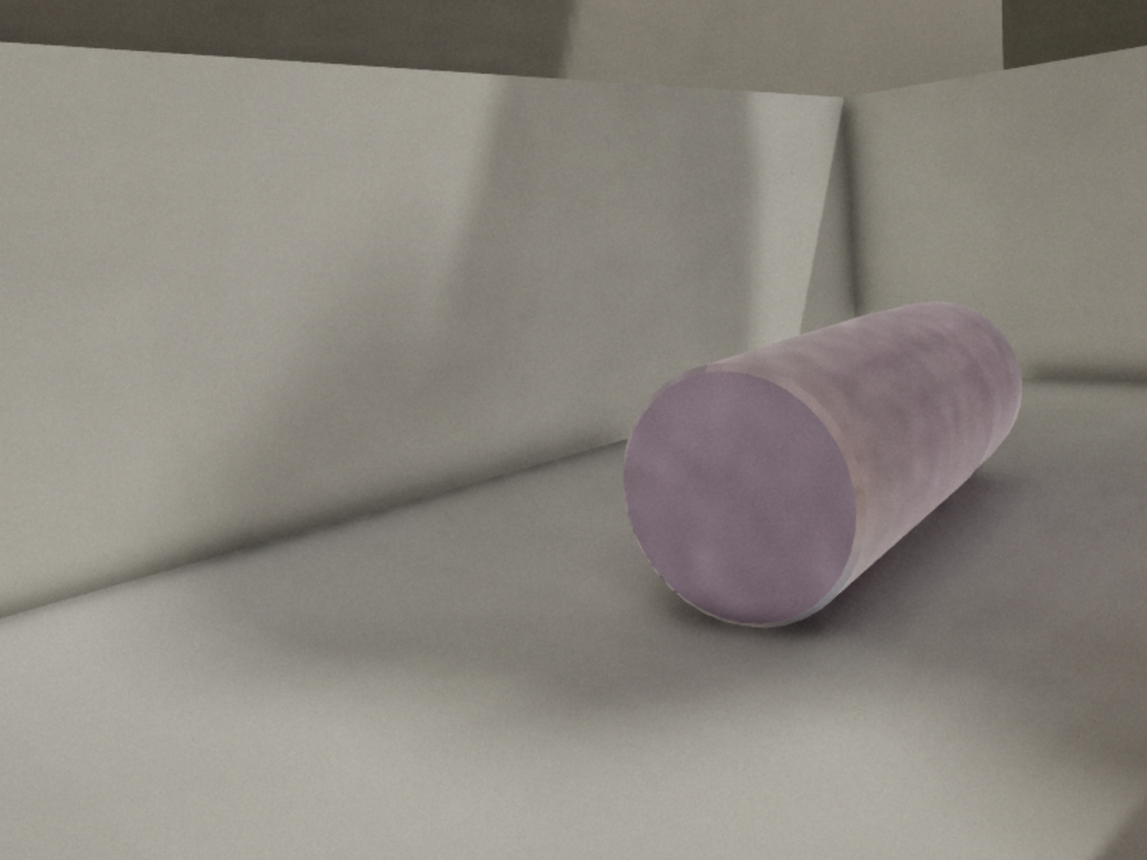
the pale pink cylinder at <822, 450> width across - 4 cm
the pale pink cylinder at <822, 450> distance to camera - 14 cm
